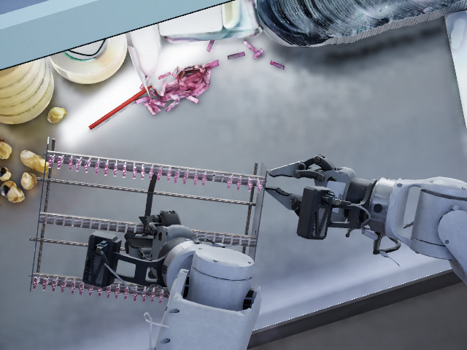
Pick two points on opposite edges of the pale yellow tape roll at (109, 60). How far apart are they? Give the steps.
Actual size: about 11.0 cm
Opposite edges: (59, 73), (126, 53)
Apparent size = sqrt((126 - 59)^2 + (73 - 53)^2) = 70 px
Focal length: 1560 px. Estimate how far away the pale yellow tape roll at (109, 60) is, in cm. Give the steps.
Distance = focal length * actual size / apparent size = 1560 * 11.0 / 70 = 245.1 cm
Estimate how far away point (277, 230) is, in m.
2.39
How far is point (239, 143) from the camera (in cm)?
243.3
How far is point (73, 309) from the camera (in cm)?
236.6
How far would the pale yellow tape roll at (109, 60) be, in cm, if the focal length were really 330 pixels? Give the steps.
Distance = focal length * actual size / apparent size = 330 * 11.0 / 70 = 51.9 cm
